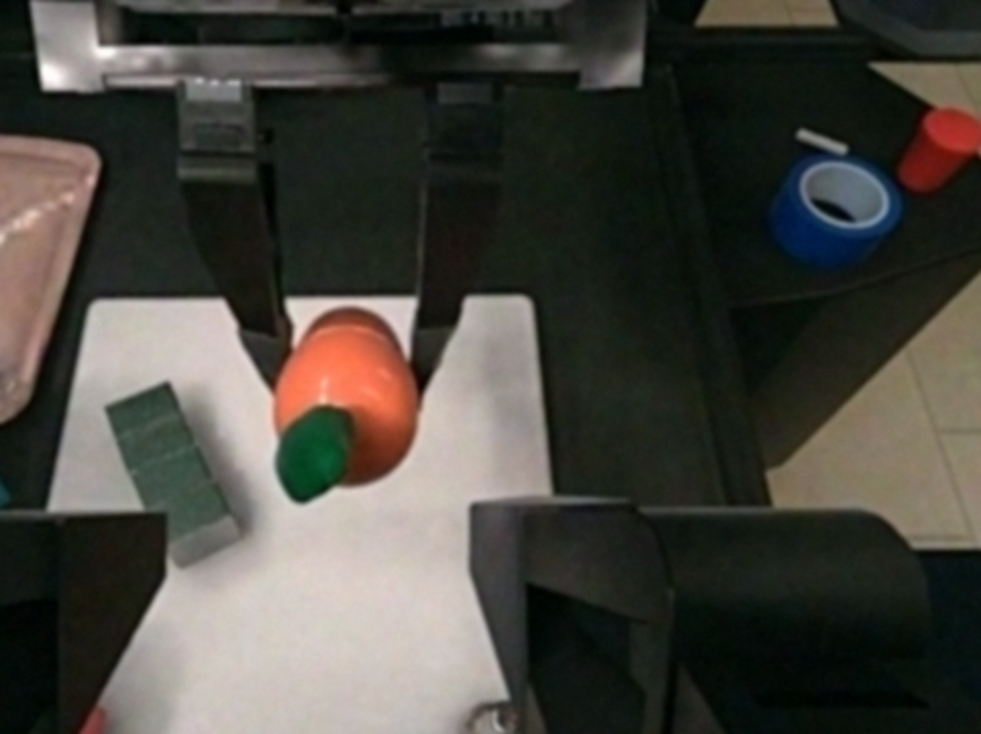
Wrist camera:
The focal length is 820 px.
Edge to edge, the red cylinder spans 5.5 cm.
Between the tape roll at [865, 202] and the orange carrot, the nearer to the camera turns out to be the orange carrot.
The orange carrot measures 3.8 cm across.
The segment joining the orange carrot at [364, 390] and the green block at [178, 433] has a length of 24.6 cm.
Looking through the camera, the green sliced block at [198, 525] is about 39.9 cm away.
To grasp the tape roll at [865, 202], the gripper must open about 9.9 cm.
